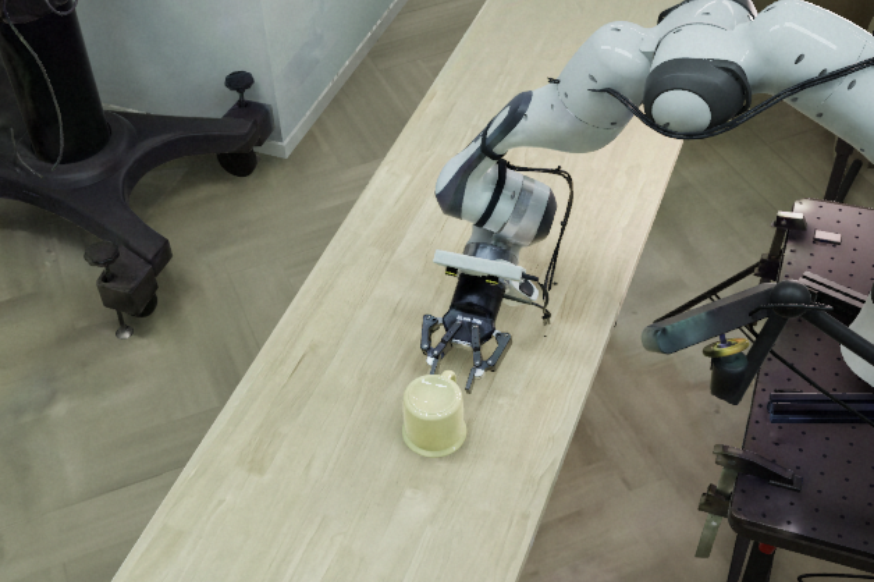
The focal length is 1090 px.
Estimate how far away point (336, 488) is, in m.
1.57
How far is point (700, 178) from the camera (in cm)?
301.4
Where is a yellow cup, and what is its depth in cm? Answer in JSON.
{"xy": [422, 426], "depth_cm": 155.2}
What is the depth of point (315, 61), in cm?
327.5
